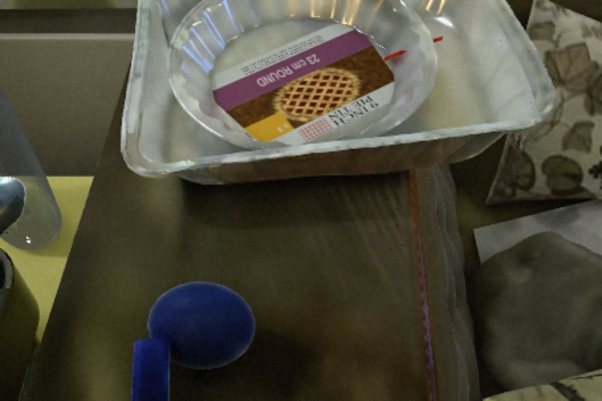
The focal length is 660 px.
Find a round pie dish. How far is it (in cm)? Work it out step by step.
Position in the image: (235, 76)
Edge pixels: (167, 71), (436, 42)
Size in pixels = √((436 - 167)² + (71 - 42)²) = 271 px
Real size ≈ 23.2 cm
Distance from the camera = focal length · real size / size in pixels = 660 · 23.2 / 271 = 56.5 cm
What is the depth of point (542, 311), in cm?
109.6
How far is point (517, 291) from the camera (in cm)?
110.0
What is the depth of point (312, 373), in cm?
42.8
